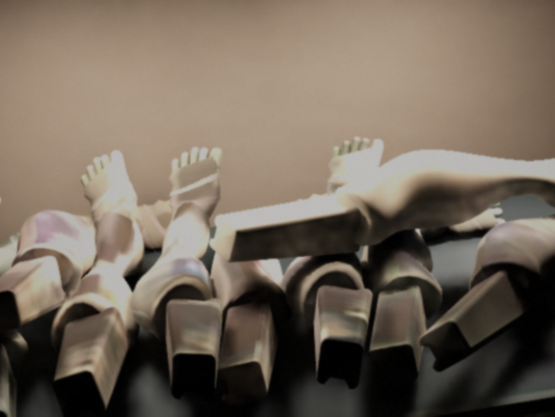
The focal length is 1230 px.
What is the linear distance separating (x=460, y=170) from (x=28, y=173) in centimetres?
29.6

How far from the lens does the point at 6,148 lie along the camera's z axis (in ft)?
2.62

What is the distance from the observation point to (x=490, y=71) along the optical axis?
33.88 inches

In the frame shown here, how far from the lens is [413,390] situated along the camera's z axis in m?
0.58

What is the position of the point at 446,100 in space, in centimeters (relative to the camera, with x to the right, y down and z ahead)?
(11.8, -7.5, 85.9)

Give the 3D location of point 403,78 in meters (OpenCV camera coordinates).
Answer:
(0.086, -0.089, 0.847)

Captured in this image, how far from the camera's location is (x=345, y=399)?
57.2cm

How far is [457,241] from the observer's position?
30.74 inches

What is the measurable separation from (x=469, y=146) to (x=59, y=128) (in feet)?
0.94

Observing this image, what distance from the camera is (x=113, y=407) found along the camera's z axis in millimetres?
578

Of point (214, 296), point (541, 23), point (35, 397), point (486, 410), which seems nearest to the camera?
point (486, 410)

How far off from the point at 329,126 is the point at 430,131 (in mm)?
74

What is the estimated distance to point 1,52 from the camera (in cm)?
78.1

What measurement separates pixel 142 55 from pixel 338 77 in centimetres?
13.4

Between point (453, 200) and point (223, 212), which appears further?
point (223, 212)

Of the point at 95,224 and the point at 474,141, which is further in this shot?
the point at 474,141

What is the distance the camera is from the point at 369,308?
0.57 meters
